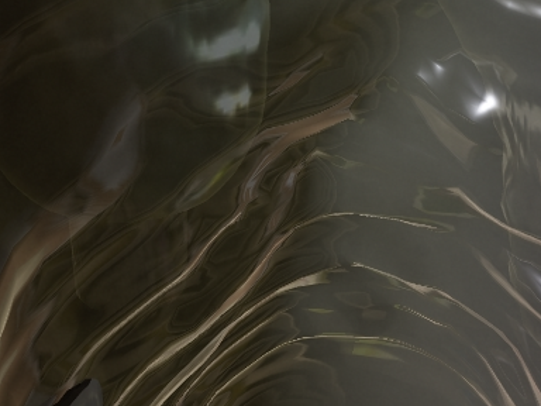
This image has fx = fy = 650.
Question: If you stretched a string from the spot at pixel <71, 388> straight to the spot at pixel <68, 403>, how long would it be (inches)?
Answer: 0.2 in.

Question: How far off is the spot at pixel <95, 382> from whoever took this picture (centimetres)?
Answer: 9.2 cm.

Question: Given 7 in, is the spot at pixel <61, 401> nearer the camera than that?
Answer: Yes.

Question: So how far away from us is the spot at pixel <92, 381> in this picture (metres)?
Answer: 0.091 m.

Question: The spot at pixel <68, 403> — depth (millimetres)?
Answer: 84 mm.

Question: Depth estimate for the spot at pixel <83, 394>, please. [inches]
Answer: 3.5 in.

